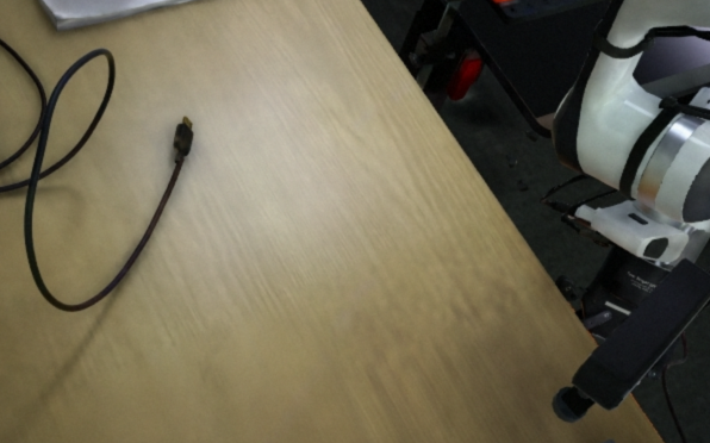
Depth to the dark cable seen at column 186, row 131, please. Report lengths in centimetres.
89.7
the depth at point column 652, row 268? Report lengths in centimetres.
96.4
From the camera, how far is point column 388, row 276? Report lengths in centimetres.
88.8
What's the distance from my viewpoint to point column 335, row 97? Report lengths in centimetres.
99.1
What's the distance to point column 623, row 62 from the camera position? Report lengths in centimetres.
84.4
